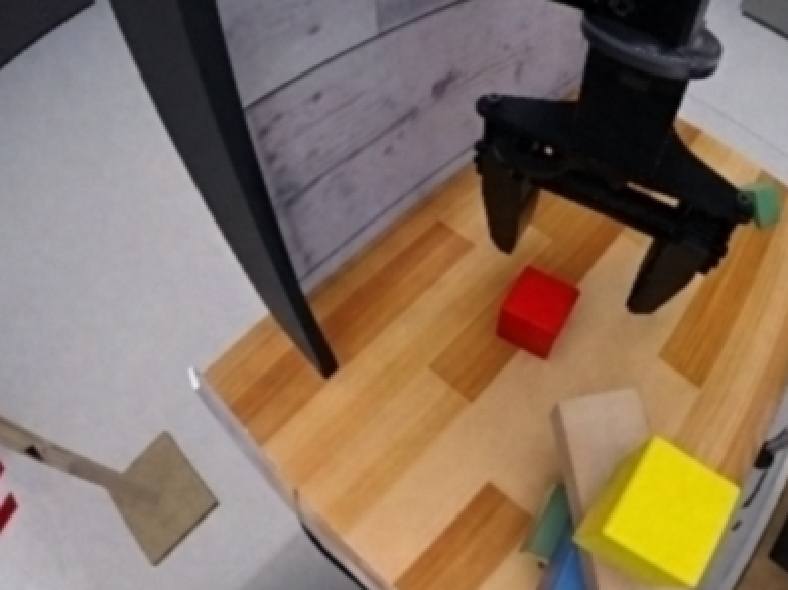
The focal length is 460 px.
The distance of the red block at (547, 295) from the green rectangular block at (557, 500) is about 4 inches.
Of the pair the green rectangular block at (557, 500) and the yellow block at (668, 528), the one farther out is the green rectangular block.
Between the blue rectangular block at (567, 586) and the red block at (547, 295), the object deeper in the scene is the red block.
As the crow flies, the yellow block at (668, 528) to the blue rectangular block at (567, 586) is 2 inches.
